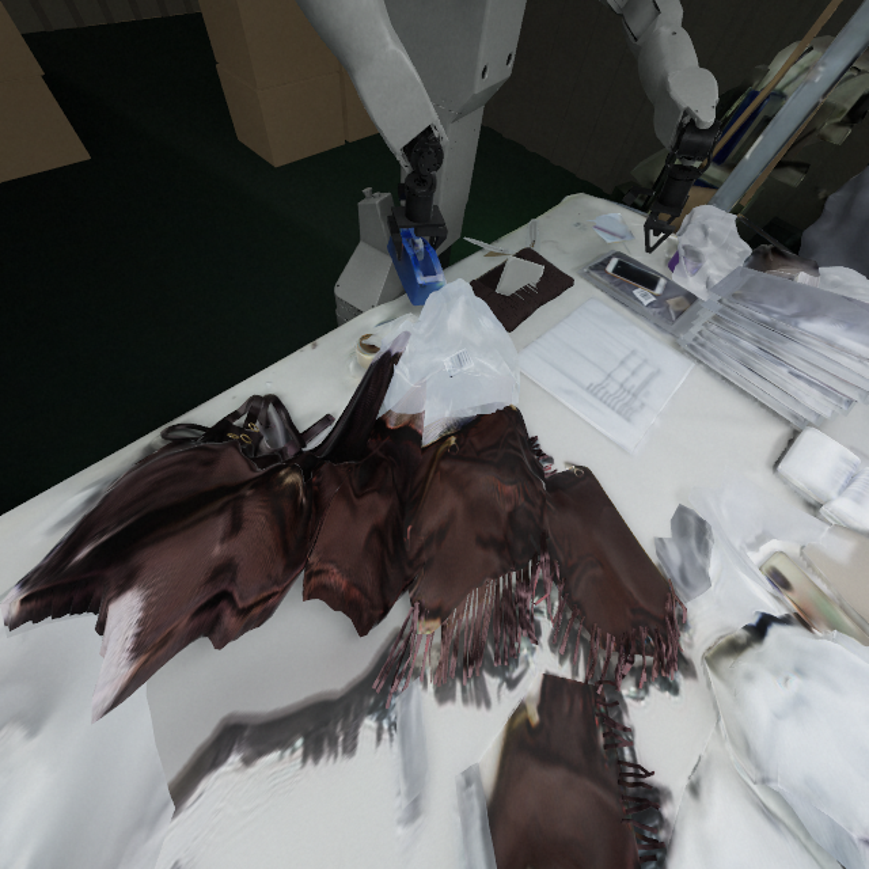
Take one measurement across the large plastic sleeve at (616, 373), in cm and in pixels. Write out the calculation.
Physical span ≈ 31.1 cm
Edge pixels: (551, 327), (662, 405)
Apparent span = √((662 − 551)² + (405 − 327)²) = 136 px
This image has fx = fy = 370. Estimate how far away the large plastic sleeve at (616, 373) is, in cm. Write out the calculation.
Distance = focal length × physical span ÷ apparent span = 370 × 31.1 ÷ 136 = 84.6 cm
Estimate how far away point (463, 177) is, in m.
1.158
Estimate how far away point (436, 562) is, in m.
0.597
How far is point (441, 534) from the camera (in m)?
0.608
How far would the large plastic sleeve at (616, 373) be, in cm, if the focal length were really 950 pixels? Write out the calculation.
Distance = focal length × physical span ÷ apparent span = 950 × 31.1 ÷ 136 = 217.2 cm
